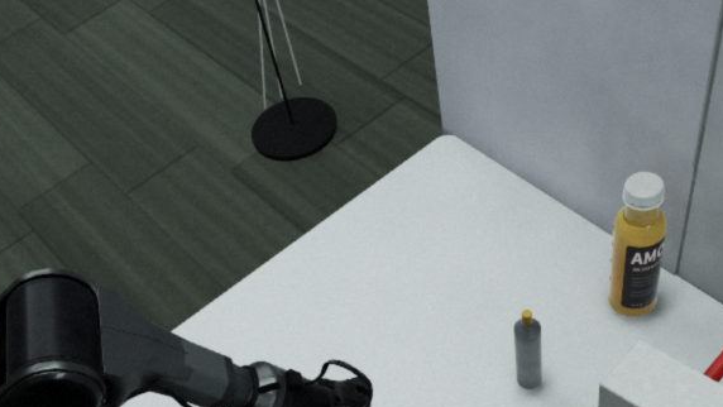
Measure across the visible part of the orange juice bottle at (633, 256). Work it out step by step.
Real size: about 5.2 cm
Edge pixels: (611, 254), (662, 260)
Size in pixels = sqrt((662 - 611)^2 + (260 - 254)^2) = 51 px
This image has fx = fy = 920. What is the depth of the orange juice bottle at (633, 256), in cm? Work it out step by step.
Depth = focal length * real size / size in pixels = 920 * 5.2 / 51 = 93.8 cm
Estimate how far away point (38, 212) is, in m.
2.53
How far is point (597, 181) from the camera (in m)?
1.09
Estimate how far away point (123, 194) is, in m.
2.51
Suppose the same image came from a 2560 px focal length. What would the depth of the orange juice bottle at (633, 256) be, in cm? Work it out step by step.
Depth = focal length * real size / size in pixels = 2560 * 5.2 / 51 = 261.0 cm
